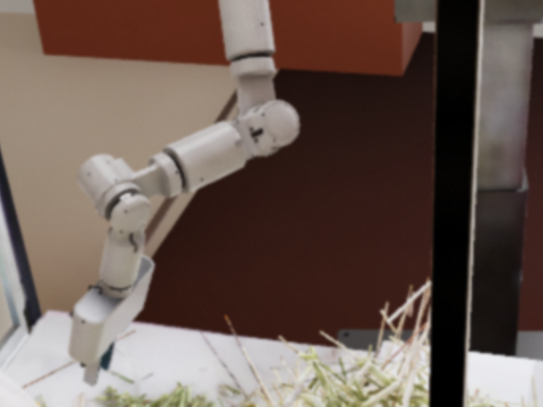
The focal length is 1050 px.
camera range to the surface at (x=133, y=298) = 149 cm
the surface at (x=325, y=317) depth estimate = 291 cm
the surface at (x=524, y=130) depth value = 172 cm
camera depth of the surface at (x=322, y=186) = 351 cm
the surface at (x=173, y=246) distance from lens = 327 cm
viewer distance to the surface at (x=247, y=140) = 149 cm
